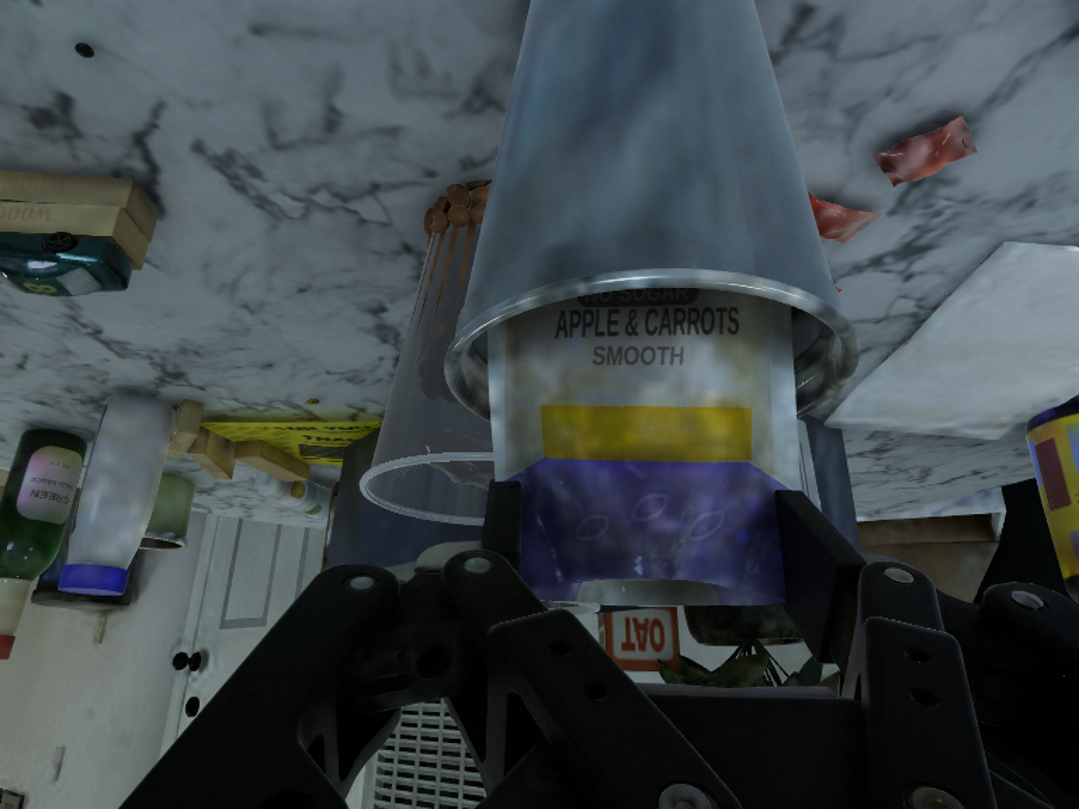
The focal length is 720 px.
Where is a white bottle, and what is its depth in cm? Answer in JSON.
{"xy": [144, 437], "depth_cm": 50.2}
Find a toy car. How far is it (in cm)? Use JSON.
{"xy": [28, 270], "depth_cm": 27.5}
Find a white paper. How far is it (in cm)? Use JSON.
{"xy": [994, 379], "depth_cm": 45.6}
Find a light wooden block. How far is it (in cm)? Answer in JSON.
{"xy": [108, 222], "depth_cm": 28.4}
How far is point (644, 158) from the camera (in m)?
0.14
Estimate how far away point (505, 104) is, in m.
0.25
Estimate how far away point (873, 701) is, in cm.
8.7
